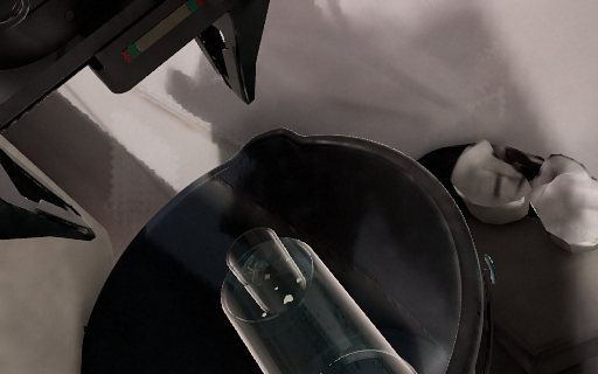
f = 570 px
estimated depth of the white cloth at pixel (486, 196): 52.0 cm
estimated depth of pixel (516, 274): 51.6 cm
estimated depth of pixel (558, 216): 48.4 cm
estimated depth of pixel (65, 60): 18.3 cm
